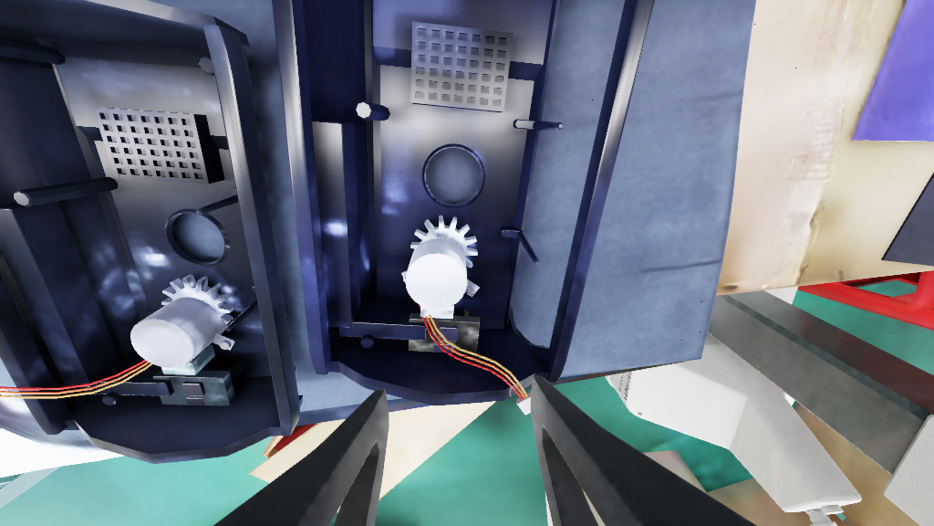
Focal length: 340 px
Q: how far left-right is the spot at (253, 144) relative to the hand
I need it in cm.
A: left by 7.5
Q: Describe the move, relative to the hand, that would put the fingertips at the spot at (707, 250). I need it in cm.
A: right by 15.3, up by 1.0 and forward by 10.4
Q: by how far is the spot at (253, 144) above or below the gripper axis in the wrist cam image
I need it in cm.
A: up by 7.5
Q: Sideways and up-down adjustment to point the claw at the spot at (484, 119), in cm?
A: right by 1.4 and up by 8.4
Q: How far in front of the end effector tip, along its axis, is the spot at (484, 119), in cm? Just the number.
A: 9.2
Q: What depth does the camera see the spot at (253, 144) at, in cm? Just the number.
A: 12.4
